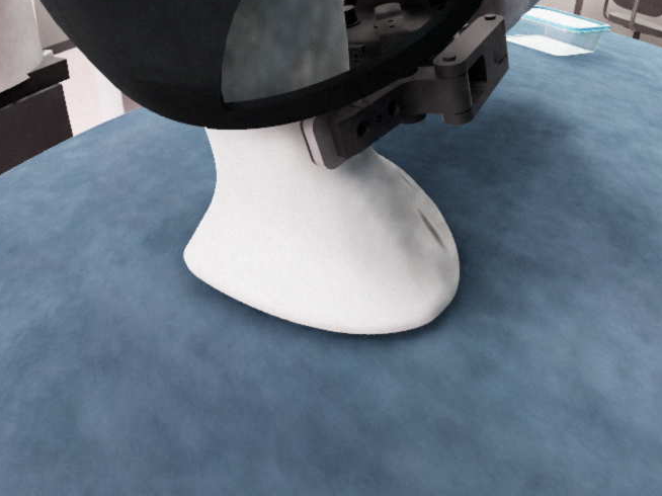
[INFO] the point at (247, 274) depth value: 18.3 centimeters
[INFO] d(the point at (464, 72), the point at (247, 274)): 10.9 centimeters
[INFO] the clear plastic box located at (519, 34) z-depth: 56.3 centimeters
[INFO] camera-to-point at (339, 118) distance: 15.4 centimeters
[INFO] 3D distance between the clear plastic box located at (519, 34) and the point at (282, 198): 53.8 centimeters
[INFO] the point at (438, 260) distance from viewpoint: 19.1 centimeters
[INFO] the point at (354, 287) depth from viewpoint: 17.4 centimeters
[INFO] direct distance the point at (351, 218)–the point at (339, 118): 4.1 centimeters
